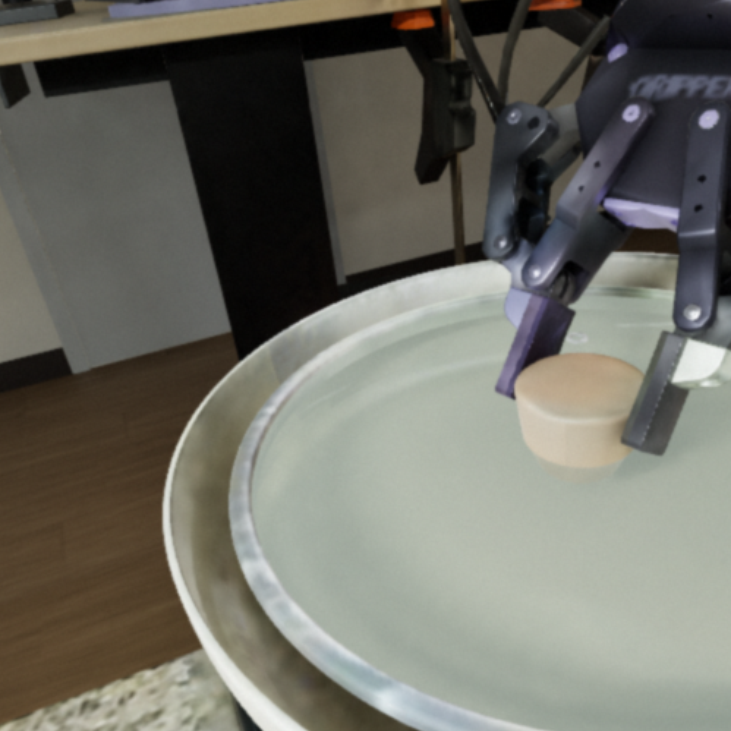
### Is the spot at pixel [393, 709] less than 7 cm out from the lens? Answer in JSON.
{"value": false}

### Identify whichever of the spot at pixel [680, 40] and the spot at pixel [135, 59] lies farther from the camera. Answer in JSON.
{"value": "spot at pixel [135, 59]"}

### What is the direct line distance between the spot at pixel [570, 383] and the spot at pixel [635, 59]? Measure in cm. Answer in JSON.
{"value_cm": 10.8}

### What is the distance between the spot at pixel [175, 611] and the spot at pixel [98, 657], measured point to point? Measure in cm. Answer in JSON.
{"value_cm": 16.3}

